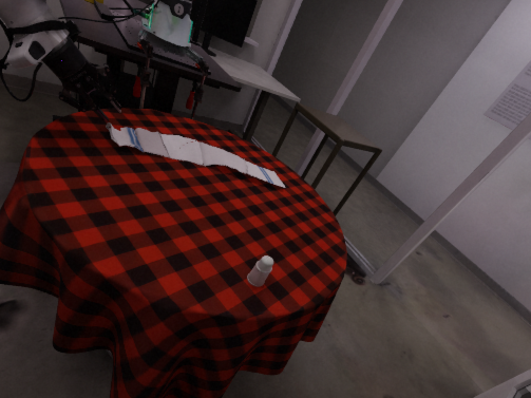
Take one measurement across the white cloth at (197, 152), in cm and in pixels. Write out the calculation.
Actual size: about 56.5 cm
Opposite edges: (108, 130), (275, 172)
Size in the image = sqrt((275 - 108)^2 + (172 - 130)^2) = 172 px
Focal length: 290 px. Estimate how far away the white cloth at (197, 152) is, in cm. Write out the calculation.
Distance from the camera = focal length * actual size / size in the image = 290 * 56.5 / 172 = 95.3 cm
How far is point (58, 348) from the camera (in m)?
0.605
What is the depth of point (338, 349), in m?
1.593
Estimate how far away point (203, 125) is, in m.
1.175
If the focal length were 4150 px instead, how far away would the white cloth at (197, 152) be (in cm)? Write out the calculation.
Distance from the camera = focal length * actual size / size in the image = 4150 * 56.5 / 172 = 1363.2 cm
